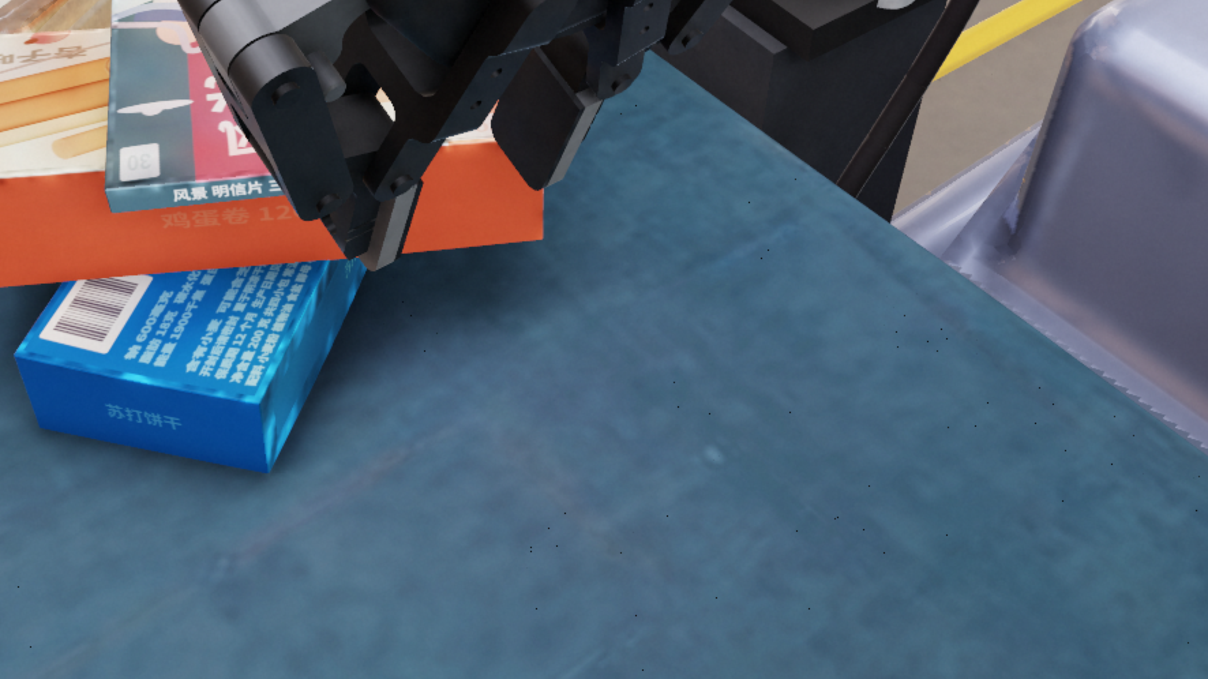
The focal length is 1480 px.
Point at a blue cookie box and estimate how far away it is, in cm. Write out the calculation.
Position in the image: (246, 351)
Edges: (26, 387), (323, 364)
Span in the image = √((323 - 26)² + (387 - 364)²) = 298 px
Physical span ≈ 11.4 cm
Depth = focal length · physical span / span in the image = 1480 · 11.4 / 298 = 56.6 cm
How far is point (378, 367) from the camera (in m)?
0.62
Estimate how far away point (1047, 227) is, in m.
0.83
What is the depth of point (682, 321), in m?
0.64
